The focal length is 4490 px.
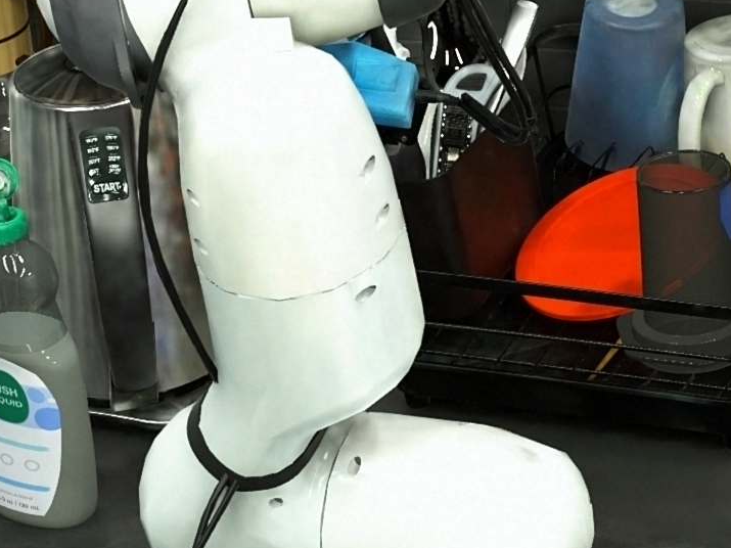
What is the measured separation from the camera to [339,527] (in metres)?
2.386

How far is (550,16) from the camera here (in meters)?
3.322

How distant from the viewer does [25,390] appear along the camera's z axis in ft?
9.580

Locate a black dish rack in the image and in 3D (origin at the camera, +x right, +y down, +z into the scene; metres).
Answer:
(614, 300), at (0.162, 0.017, 2.921)

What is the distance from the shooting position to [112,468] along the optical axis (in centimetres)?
303.3

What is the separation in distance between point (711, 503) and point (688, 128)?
1.173ft

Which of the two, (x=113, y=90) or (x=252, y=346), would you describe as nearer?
(x=252, y=346)

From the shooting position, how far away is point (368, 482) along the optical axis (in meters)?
2.383

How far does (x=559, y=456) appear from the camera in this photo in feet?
7.846

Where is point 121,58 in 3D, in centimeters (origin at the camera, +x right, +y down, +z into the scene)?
(-12.4, -10.9, 227.2)

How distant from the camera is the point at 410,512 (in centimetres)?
237.0

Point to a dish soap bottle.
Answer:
[33, 476]

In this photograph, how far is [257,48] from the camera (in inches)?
89.12

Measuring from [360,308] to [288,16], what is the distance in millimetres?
153

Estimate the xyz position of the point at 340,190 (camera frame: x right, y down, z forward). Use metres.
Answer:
(-0.012, -0.042, 2.255)

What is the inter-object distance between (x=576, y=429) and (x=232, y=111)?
830 mm

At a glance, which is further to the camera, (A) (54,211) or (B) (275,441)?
(A) (54,211)

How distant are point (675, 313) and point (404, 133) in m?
0.210

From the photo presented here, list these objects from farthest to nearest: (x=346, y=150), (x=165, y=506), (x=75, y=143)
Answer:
(x=75, y=143)
(x=165, y=506)
(x=346, y=150)
